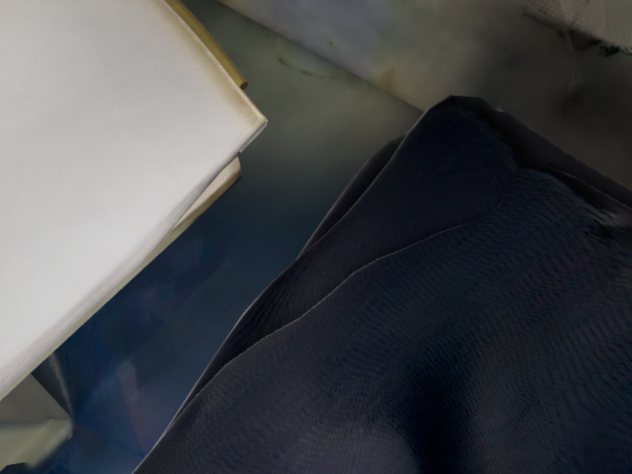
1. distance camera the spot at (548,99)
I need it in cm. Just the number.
110.3
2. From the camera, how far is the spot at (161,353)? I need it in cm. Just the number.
120.9
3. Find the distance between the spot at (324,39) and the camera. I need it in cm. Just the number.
132.5
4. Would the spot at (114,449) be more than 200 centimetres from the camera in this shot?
no
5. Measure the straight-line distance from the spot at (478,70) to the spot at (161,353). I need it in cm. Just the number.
80.1
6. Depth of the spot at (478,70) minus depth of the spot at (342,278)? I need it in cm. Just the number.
67.3
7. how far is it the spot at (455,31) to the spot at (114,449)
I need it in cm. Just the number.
97.4
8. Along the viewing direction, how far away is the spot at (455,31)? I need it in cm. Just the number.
108.0
